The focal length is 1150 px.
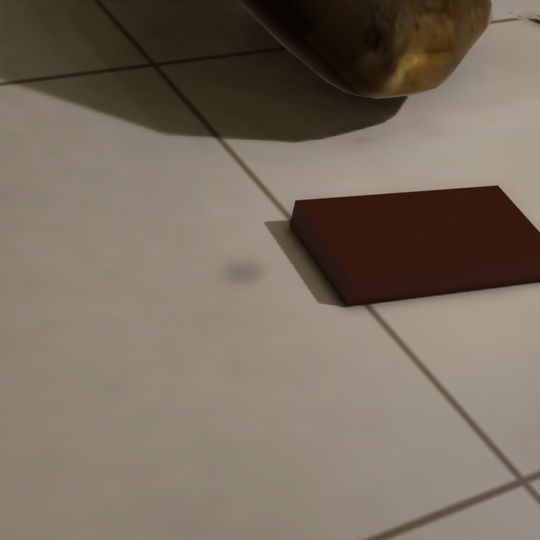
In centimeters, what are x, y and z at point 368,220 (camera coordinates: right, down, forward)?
(4.3, -2.2, 50.3)

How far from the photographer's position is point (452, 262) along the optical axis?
0.490 meters

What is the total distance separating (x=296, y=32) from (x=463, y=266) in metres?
0.130

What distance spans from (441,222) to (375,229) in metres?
0.033

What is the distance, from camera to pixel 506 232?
515 millimetres

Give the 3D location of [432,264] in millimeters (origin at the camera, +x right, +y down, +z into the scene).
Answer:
(68, -2, 486)

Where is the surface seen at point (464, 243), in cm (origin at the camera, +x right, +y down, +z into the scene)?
(8.5, -1.1, 50.3)

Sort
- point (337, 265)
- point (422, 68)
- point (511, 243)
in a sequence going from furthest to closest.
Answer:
point (422, 68) → point (511, 243) → point (337, 265)

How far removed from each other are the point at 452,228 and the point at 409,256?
0.033m

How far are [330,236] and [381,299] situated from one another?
0.112ft

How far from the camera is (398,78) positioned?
55.3cm

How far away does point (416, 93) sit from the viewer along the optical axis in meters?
0.582

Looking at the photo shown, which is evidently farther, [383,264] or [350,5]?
[350,5]

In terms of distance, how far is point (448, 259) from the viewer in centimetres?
49.1

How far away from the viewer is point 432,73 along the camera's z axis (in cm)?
57.2

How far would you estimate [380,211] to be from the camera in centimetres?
51.0

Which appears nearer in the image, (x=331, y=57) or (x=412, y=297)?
(x=412, y=297)

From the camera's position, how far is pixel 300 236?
1.658 ft

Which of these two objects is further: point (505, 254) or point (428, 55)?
point (428, 55)

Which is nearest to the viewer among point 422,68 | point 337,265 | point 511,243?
point 337,265

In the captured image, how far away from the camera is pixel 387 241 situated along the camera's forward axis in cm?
49.3

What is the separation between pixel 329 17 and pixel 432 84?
0.088 m

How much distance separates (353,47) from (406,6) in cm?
5.0
